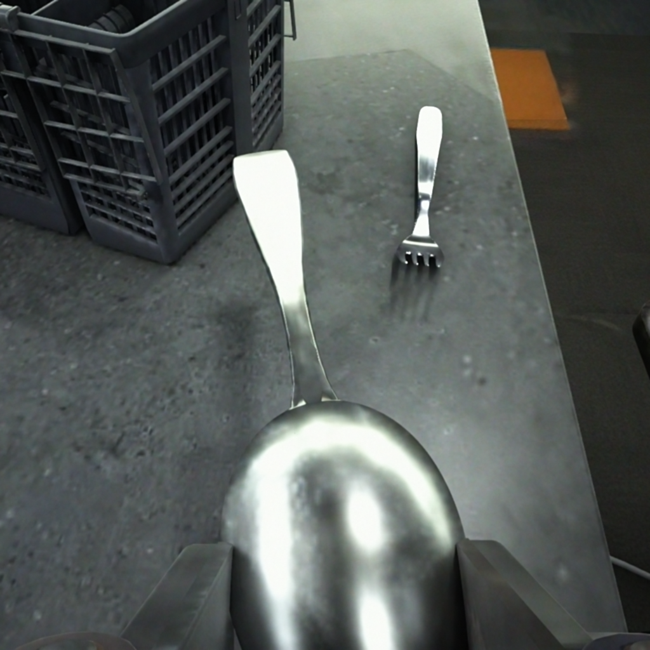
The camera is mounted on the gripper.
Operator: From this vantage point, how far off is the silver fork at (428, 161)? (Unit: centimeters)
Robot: 37.1 cm, roughly.
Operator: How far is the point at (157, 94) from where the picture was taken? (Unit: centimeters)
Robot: About 26.1 cm from the camera.
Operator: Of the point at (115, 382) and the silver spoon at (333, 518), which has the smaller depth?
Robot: It looks like the silver spoon at (333, 518) is nearer.
